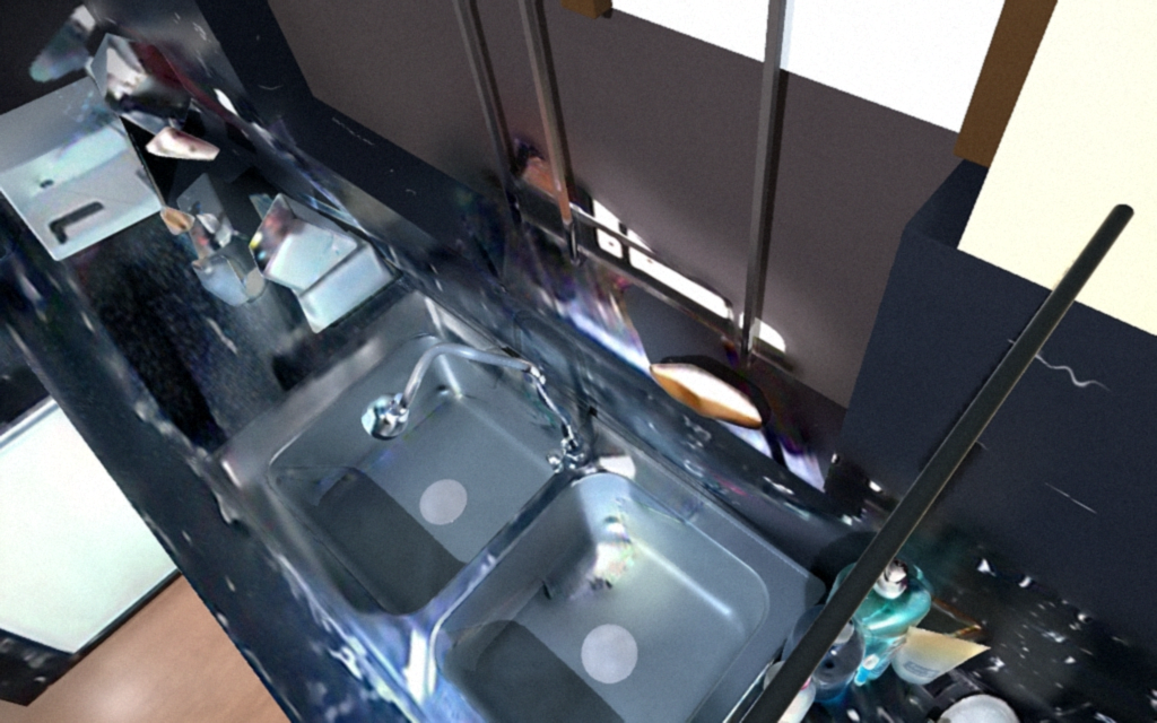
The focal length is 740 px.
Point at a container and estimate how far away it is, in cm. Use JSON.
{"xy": [298, 242], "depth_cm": 124.4}
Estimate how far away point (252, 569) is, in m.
1.066
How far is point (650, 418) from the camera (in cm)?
101.9
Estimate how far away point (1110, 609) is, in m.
0.607
